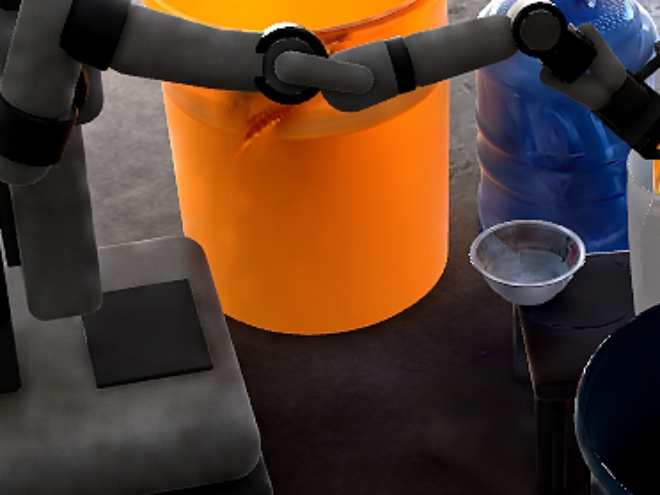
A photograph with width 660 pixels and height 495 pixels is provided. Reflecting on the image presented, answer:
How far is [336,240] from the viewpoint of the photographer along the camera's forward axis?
3511mm

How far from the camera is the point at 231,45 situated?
2865 millimetres

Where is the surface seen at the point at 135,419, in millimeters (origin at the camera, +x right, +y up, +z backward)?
(-240, -213, -3179)

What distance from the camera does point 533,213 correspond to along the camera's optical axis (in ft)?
12.040

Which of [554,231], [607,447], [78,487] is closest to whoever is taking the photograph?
[607,447]

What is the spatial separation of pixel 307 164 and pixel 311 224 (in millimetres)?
100

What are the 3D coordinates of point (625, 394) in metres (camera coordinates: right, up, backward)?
(0.314, -0.157, -2.726)

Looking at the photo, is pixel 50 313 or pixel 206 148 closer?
pixel 50 313

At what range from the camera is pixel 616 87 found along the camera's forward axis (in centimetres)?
294.1

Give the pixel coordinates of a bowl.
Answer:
(547, 251)

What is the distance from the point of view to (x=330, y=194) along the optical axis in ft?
11.366

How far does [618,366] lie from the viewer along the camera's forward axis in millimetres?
2693

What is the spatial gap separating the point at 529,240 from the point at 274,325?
419mm

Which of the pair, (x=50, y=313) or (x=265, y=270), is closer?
(x=50, y=313)

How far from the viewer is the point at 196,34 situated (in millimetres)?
2861

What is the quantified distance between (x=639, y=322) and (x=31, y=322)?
965 millimetres

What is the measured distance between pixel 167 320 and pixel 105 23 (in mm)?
605

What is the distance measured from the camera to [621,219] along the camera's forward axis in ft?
12.091
